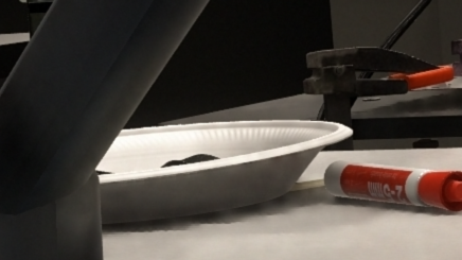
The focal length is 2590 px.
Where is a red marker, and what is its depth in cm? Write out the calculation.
Position in the image: (369, 176)
Opposite edges: (377, 200), (381, 164)
Apparent size = √((381 − 377)² + (200 − 164)²) = 36 px
Real size ≈ 1.7 cm
Depth = focal length × real size ÷ apparent size = 2590 × 1.7 ÷ 36 = 122.3 cm
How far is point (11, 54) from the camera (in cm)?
275.0
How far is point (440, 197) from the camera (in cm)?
118.9
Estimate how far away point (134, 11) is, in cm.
62.7
